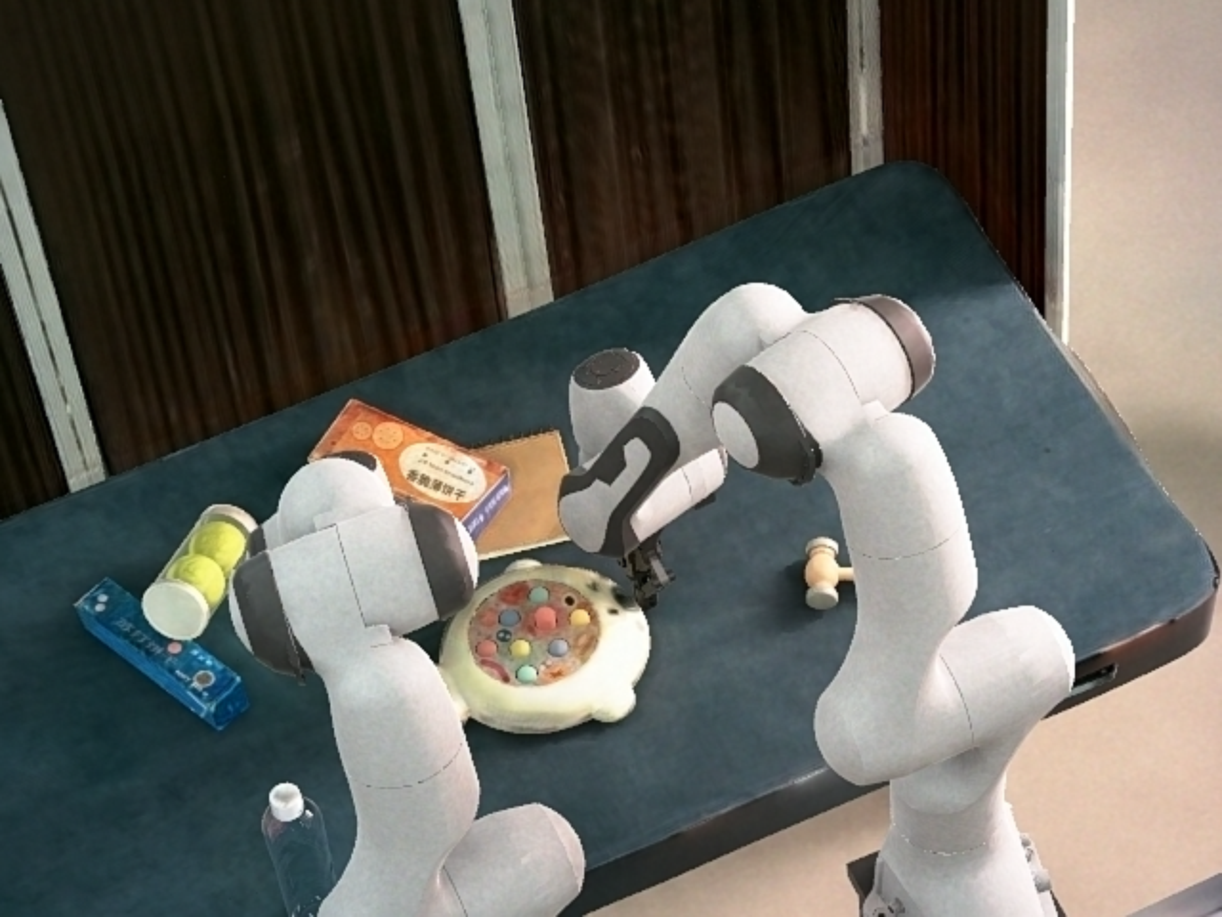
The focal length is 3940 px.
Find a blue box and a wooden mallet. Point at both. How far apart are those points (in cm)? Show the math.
Blue box: at (142, 650), depth ≈ 416.5 cm
Wooden mallet: at (827, 574), depth ≈ 416.8 cm
Difference across the image ≈ 73.0 cm
Depth difference = 416.8 − 416.5 = 0.3 cm
Distance = √(difference across the image² + depth difference²) = √(73.0² + 0.3²) = 73.0 cm
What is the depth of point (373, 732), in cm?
340.0
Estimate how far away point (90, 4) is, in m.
4.21
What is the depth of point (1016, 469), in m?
4.27
